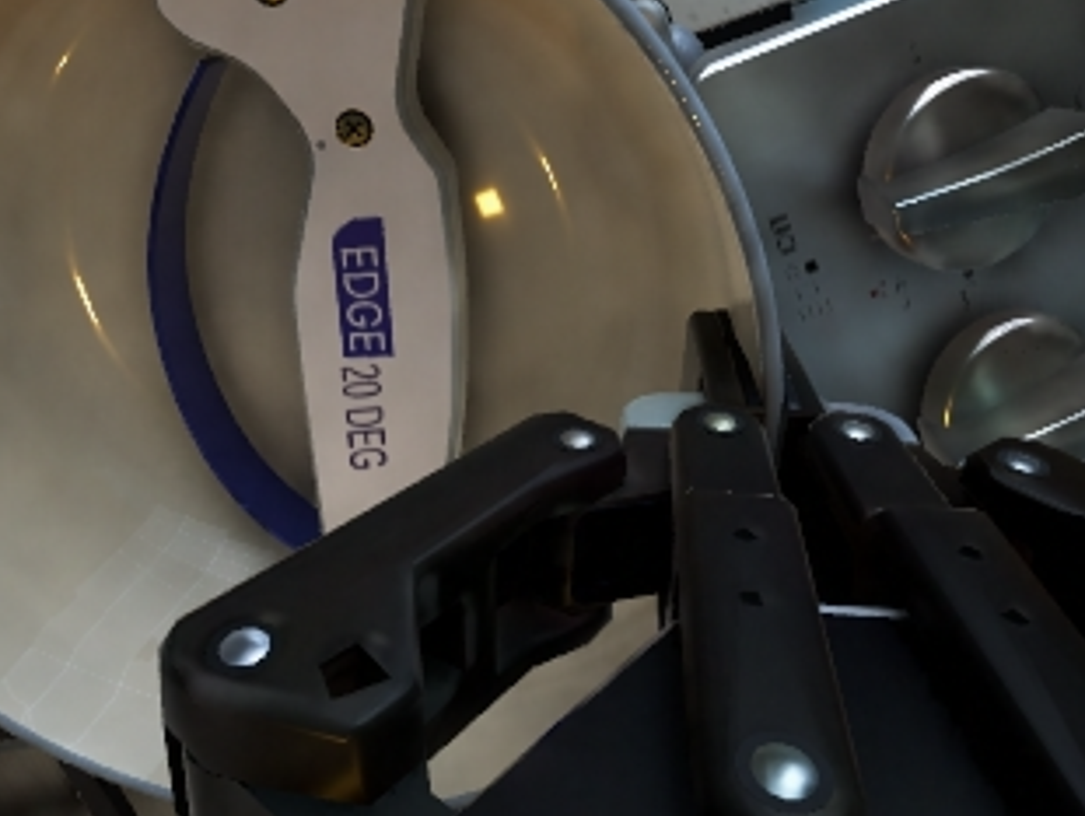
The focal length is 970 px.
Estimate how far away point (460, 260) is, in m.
0.19
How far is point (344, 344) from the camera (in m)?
0.20
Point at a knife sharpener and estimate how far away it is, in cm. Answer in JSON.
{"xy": [337, 5], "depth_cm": 17.2}
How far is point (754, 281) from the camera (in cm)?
12.9
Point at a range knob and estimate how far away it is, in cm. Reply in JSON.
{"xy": [939, 180], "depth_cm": 22.7}
